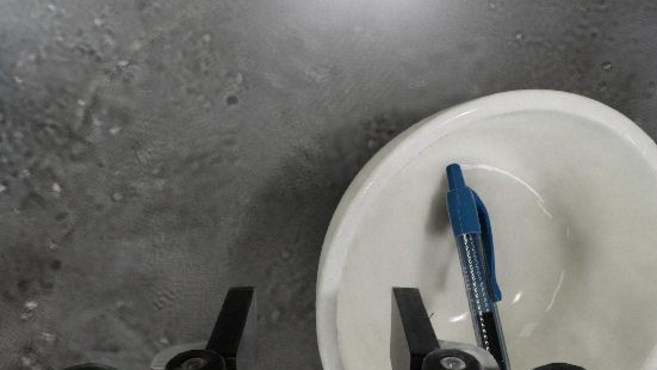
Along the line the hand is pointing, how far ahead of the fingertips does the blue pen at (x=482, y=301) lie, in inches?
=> about 1.8 inches
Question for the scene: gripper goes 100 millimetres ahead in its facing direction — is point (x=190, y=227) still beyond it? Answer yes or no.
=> no
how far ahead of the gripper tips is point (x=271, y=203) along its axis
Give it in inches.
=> about 2.7 inches
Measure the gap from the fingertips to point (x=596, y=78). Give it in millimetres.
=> about 164 millimetres
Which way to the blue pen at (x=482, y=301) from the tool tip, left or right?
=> right
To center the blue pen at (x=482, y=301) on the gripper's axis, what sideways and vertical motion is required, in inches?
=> 2.2 inches right; 0.6 inches down
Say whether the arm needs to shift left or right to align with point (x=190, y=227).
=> left
